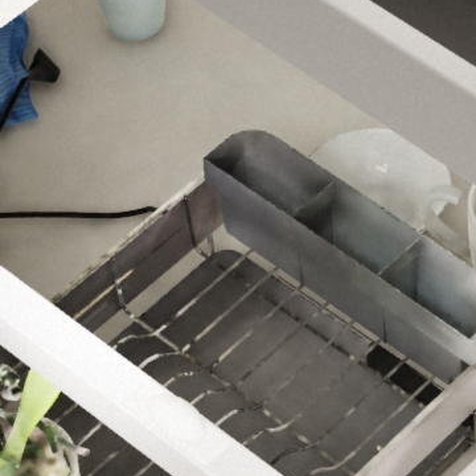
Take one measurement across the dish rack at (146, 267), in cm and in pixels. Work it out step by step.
Actual size: about 33.0 cm
Edges: (115, 245), (441, 441)
Size in the image = sqrt((441 - 115)^2 + (441 - 245)^2) = 380 px
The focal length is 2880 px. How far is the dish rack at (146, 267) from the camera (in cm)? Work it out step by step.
Depth = focal length * actual size / size in the image = 2880 * 33.0 / 380 = 250.1 cm
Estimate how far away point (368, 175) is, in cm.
263.4
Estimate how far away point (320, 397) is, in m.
2.41
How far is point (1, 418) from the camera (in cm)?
201.7
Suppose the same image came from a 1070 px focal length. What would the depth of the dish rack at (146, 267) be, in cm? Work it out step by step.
Depth = focal length * actual size / size in the image = 1070 * 33.0 / 380 = 92.9 cm
